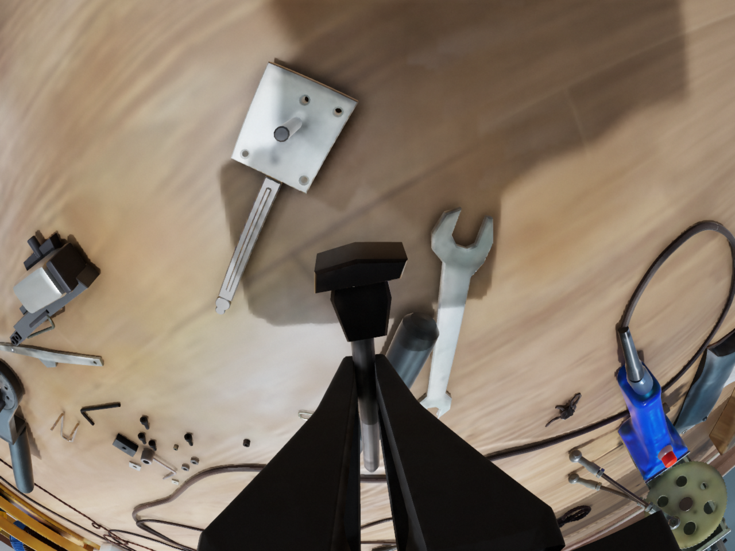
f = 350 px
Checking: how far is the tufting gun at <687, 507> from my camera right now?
Roughly 6.2 in.
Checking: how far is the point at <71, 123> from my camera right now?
Roughly 3.8 in.
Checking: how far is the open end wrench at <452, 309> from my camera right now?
Roughly 5.9 in.
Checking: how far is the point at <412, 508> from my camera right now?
Roughly 1.8 in.
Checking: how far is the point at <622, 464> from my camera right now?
Roughly 12.1 in.
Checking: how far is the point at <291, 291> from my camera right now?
Roughly 5.7 in.
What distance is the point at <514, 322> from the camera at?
Approximately 6.4 in.
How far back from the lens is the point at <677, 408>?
10.3 in or so.
